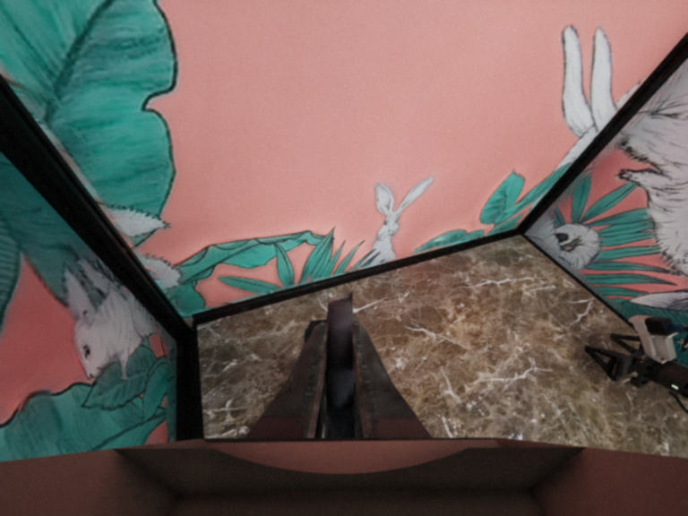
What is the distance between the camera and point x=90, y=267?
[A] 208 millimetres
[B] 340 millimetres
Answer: B
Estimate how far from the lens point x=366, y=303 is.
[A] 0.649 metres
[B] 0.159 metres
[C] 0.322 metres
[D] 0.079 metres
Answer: A
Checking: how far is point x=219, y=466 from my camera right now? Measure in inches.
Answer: 0.5 inches
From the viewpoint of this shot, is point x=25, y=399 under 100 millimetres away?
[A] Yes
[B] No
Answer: B
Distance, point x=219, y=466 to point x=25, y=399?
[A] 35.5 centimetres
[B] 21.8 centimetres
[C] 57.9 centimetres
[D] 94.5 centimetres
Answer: A
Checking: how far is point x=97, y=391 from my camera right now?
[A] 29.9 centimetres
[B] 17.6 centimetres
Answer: A
